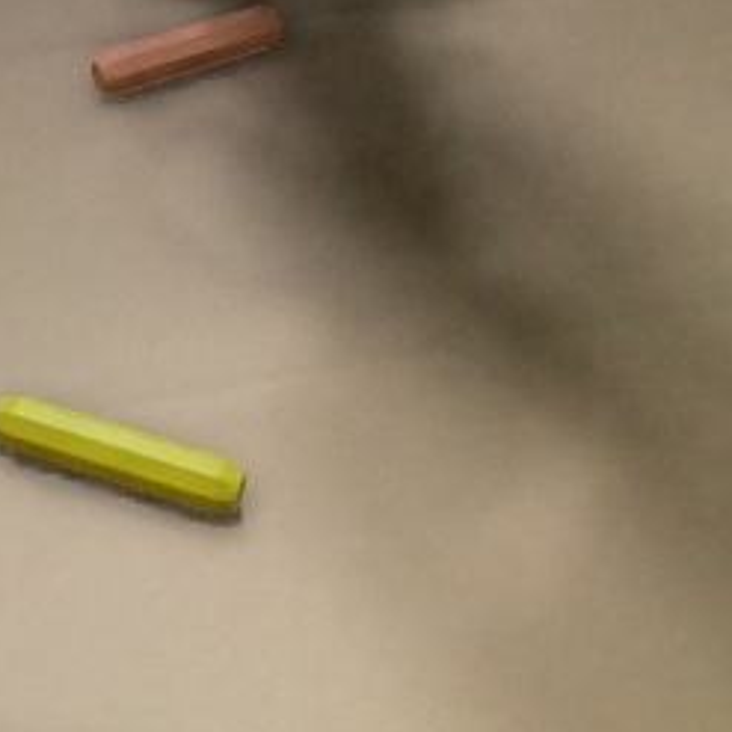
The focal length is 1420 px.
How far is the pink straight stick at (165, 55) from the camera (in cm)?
61.7
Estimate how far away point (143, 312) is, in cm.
51.2
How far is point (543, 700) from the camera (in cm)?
42.4
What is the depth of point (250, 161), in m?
0.566
